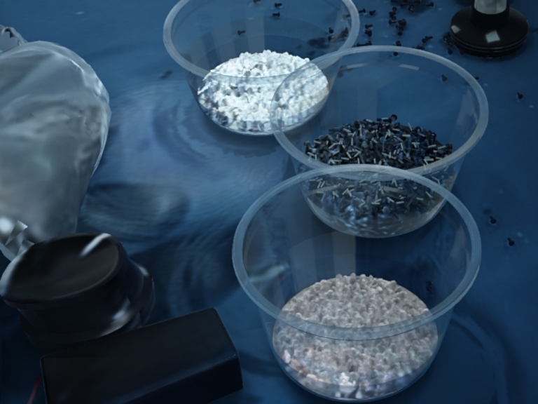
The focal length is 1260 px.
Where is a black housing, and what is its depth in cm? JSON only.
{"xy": [490, 29], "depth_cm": 96.1}
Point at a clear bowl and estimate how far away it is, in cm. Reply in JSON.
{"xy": [424, 240], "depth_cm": 75.1}
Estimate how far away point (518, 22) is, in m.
0.970
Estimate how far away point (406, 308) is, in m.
0.747
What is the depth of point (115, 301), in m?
0.745
